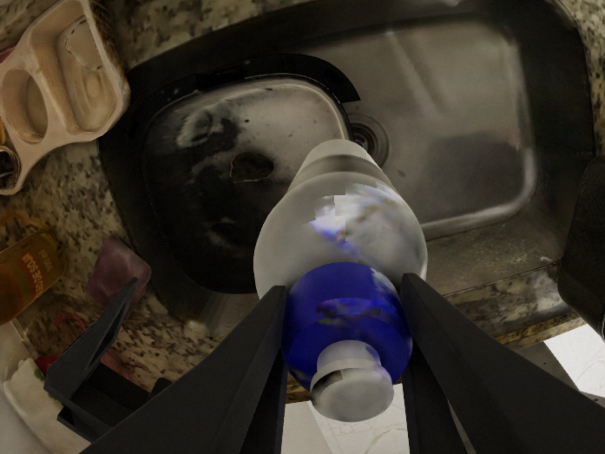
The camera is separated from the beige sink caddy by 25.9 centimeters.
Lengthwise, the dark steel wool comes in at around 5.6 centimeters.
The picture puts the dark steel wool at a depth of 42.7 centimeters.
